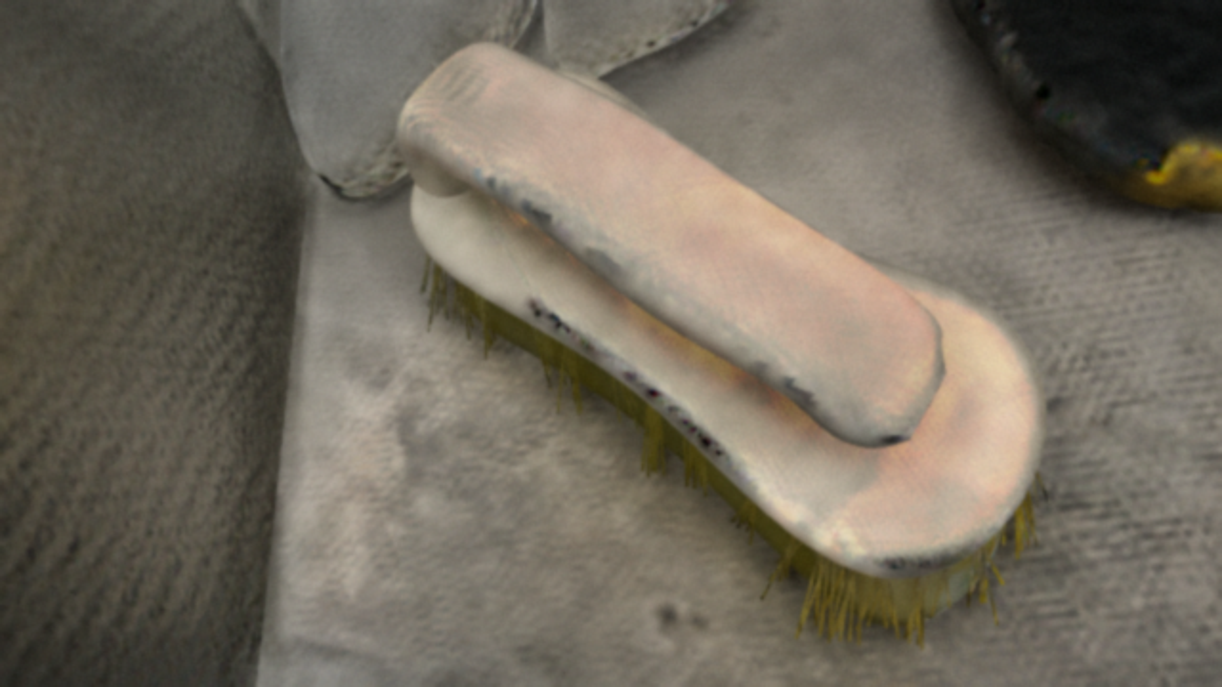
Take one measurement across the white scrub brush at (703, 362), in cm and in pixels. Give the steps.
Real size ~ 14.8 cm
Opposite edges: (412, 194), (1023, 547)
Size in pixels = sqrt((1023 - 412)**2 + (547 - 194)**2) = 706 px
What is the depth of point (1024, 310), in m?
0.208
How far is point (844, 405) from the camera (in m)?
0.130
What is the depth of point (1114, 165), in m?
0.197
